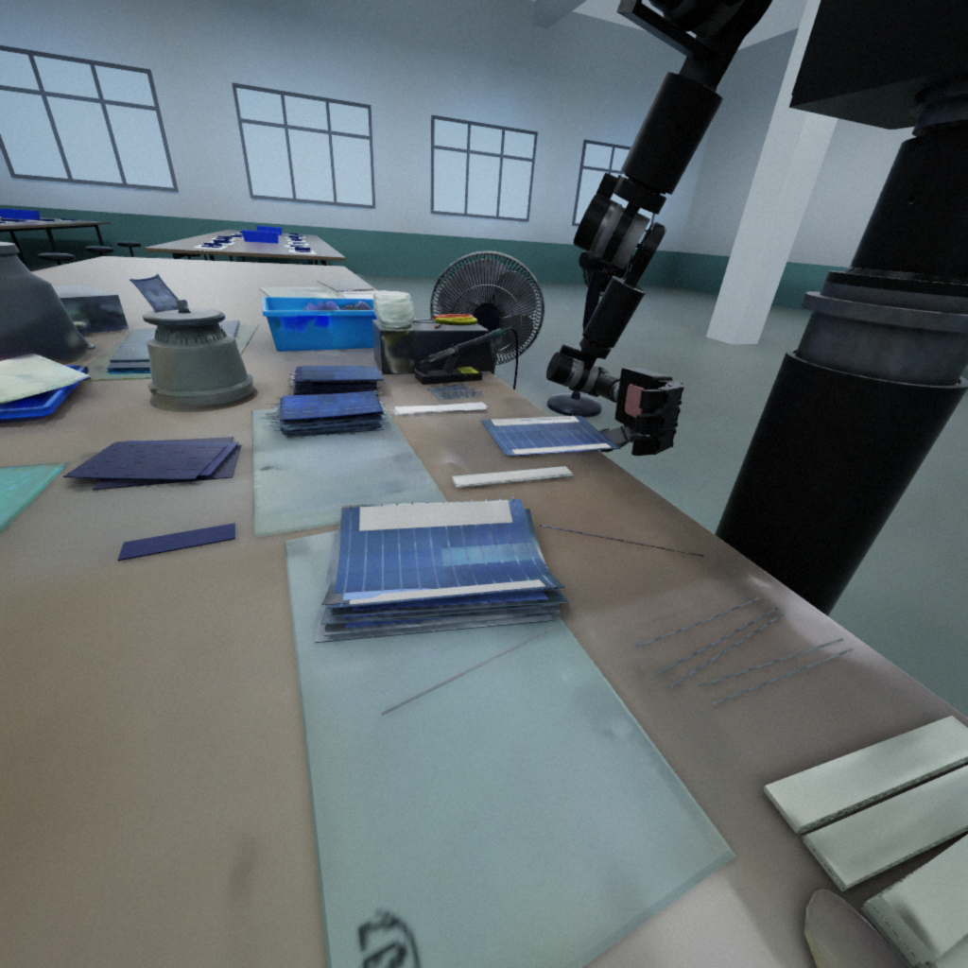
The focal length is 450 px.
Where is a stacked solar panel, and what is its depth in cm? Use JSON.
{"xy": [429, 543], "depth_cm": 48.9}
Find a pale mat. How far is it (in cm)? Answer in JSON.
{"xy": [524, 750], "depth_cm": 31.1}
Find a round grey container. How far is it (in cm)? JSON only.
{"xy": [207, 360], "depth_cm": 78.5}
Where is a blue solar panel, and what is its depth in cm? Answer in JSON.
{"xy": [540, 428], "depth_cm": 83.0}
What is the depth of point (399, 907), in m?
0.235
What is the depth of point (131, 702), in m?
0.324
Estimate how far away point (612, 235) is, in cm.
86.0
